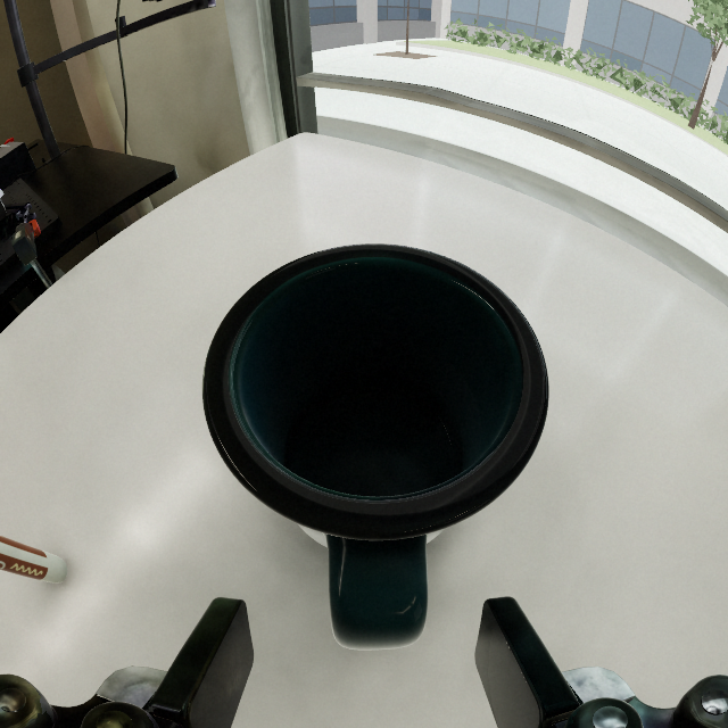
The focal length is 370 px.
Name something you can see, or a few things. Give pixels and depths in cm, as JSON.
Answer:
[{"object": "red marker", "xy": [35, 560], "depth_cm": 11.7}, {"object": "dark teal mug", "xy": [328, 345], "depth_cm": 16.3}]

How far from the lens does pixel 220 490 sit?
174 millimetres

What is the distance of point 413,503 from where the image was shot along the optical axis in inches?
3.19

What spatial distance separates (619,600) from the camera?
5.19 inches

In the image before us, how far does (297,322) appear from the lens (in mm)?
140

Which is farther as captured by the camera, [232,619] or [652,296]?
[652,296]

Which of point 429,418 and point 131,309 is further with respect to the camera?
point 131,309

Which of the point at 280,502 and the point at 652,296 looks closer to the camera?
the point at 280,502

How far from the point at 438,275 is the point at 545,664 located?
4.64 inches

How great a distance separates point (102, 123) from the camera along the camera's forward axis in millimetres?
965

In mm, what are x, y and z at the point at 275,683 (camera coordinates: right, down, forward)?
(-39, 141, 119)

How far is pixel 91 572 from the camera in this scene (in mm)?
141

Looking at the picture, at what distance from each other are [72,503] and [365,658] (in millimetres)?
183

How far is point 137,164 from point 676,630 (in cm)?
70.1

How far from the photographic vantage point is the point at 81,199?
355 mm

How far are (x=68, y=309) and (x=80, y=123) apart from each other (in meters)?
1.599

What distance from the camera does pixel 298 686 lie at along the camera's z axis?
0.119 metres

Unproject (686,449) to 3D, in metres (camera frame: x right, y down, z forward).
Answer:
(0.212, 0.056, 0.176)
